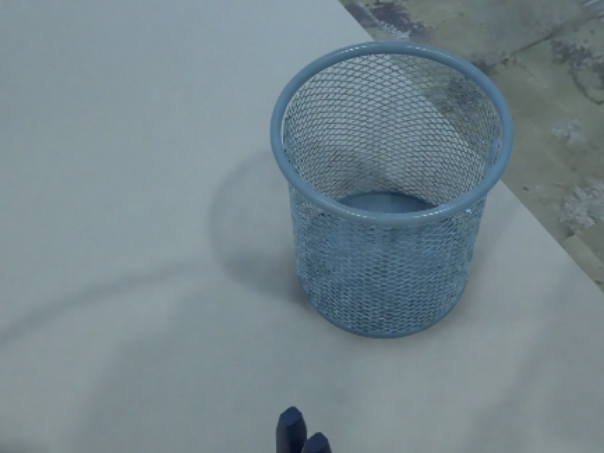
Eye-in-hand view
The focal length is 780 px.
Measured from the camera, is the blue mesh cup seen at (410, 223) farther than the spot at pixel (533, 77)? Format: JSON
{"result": false}

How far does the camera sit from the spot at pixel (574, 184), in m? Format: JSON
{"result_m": 1.696}

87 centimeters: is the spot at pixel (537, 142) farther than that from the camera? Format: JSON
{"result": true}

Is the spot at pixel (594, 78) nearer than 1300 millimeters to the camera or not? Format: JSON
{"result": false}

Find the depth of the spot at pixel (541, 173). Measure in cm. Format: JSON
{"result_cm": 171.9}

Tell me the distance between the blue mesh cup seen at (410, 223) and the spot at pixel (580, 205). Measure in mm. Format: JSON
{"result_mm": 1512}

